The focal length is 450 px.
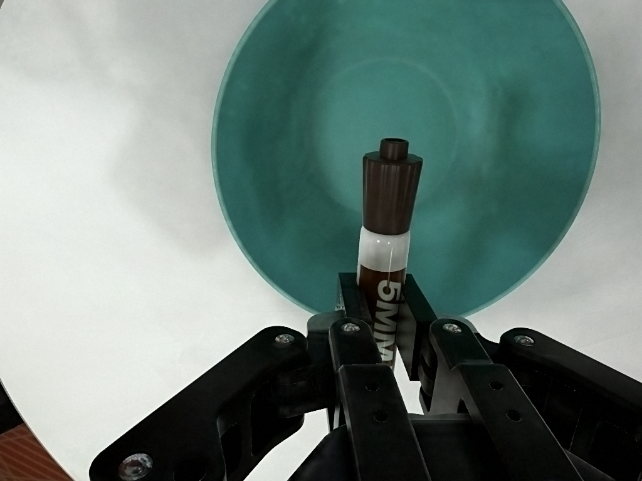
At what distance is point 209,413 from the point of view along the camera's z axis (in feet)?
0.298

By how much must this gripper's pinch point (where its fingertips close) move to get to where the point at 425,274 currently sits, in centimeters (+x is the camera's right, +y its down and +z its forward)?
(3.9, -0.2, 8.3)

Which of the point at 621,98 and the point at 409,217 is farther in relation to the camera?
the point at 621,98

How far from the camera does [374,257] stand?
0.478 ft

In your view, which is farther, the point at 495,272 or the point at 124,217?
the point at 124,217

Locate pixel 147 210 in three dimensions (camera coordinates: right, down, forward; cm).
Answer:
(-10.4, -1.8, 26.6)

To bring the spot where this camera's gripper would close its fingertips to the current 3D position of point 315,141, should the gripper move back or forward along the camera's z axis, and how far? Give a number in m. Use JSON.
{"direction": "forward", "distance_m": 0.083}

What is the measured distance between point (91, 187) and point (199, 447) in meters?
0.220

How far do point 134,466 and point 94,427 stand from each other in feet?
0.959

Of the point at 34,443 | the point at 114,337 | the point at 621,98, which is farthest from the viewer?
the point at 34,443

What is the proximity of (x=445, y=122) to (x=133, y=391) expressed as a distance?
0.272m

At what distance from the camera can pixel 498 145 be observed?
0.815 ft

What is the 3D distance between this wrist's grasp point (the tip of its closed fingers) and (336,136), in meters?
0.116

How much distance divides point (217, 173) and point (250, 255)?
4.0 centimetres

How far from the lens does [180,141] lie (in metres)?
0.253

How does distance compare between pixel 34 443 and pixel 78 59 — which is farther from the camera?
pixel 34 443

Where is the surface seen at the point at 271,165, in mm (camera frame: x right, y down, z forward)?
(-28, -42, 246)

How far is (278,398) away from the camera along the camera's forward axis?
12.0cm

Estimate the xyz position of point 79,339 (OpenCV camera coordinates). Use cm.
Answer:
(-16.0, 6.5, 29.5)

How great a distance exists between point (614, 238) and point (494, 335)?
99 mm

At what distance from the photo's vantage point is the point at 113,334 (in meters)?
0.295

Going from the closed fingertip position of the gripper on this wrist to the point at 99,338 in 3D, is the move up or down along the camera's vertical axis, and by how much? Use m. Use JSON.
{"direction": "down", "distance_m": 0.043}

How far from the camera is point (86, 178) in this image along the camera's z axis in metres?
0.257

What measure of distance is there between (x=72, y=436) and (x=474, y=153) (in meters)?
0.337

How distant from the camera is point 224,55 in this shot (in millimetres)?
238

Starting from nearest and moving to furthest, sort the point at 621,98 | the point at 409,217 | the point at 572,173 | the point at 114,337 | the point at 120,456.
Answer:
the point at 120,456 → the point at 409,217 → the point at 572,173 → the point at 621,98 → the point at 114,337

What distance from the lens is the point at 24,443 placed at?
0.650 m
